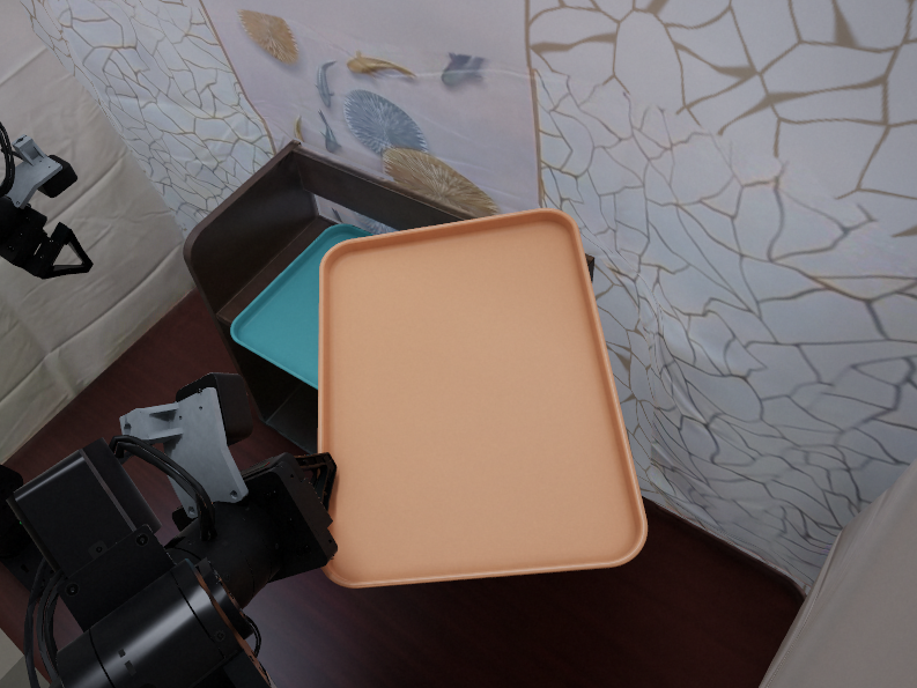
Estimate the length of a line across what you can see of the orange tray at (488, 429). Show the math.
Actual size ≈ 21.6 cm
Edges: (318, 409), (614, 384)
Size in pixels = sqrt((614 - 318)^2 + (409 - 384)^2) = 297 px
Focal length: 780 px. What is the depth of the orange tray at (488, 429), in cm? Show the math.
Depth = focal length * actual size / size in pixels = 780 * 21.6 / 297 = 56.7 cm
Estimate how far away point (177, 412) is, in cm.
48.7
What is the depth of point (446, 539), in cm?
52.5
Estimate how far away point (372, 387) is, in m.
0.602
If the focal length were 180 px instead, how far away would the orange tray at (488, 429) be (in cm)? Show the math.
Depth = focal length * actual size / size in pixels = 180 * 21.6 / 297 = 13.1 cm
